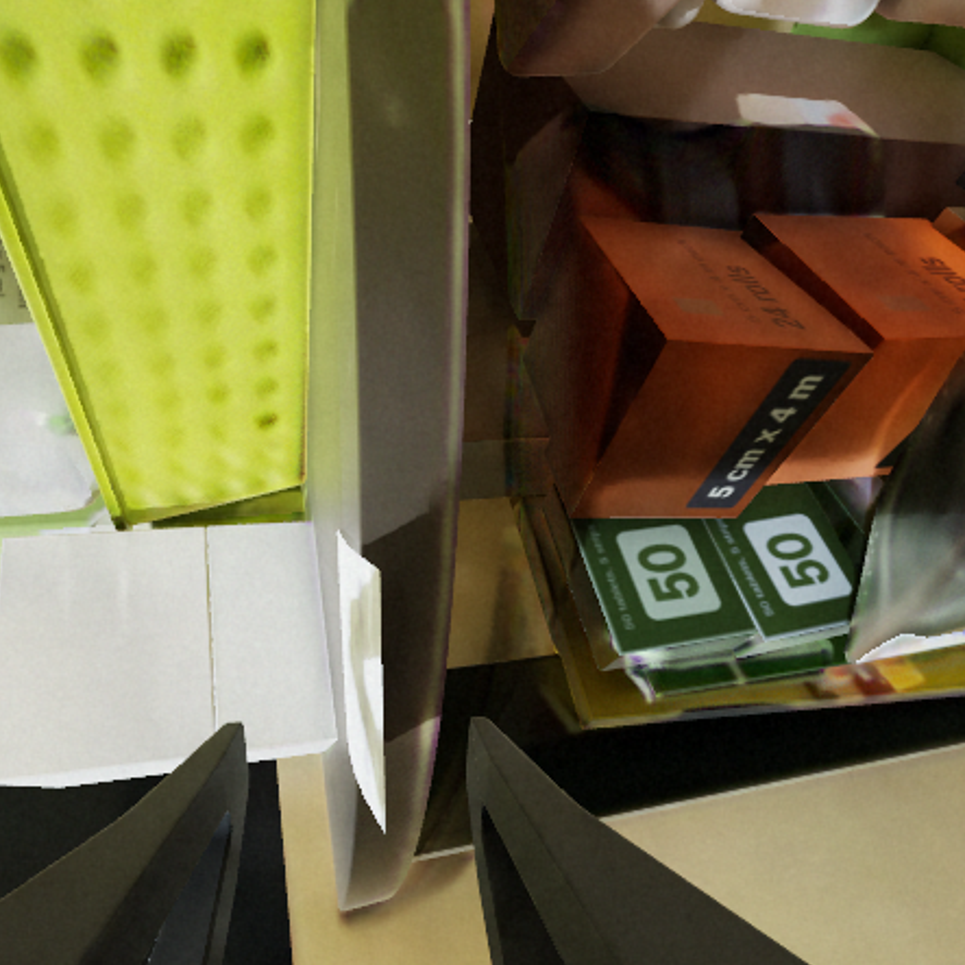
### what's the in-plane offset to the orange box at column 665, row 349 from the tool tip's line
9.5 centimetres to the right and 5.3 centimetres up to line up with the orange box at column 665, row 349.

### Am I to the right of the white carton at column 72, row 665, meaning I should slide left?
Yes

### Tell me the up/down offset of pixel column 541, row 29 relative to the end effector's line of sight in the wrist image.
14.2 centimetres up relative to the gripper axis.

### What's the fingertip-to-target distance if the target is pixel column 563, row 645?
Something like 17.8 centimetres.

### What distance along the pointing axis separates the jaws from the white carton at column 72, row 665?
7.8 centimetres along the approach axis.

### From the camera, how far is the orange box at column 665, row 349?
19.5 centimetres or so.

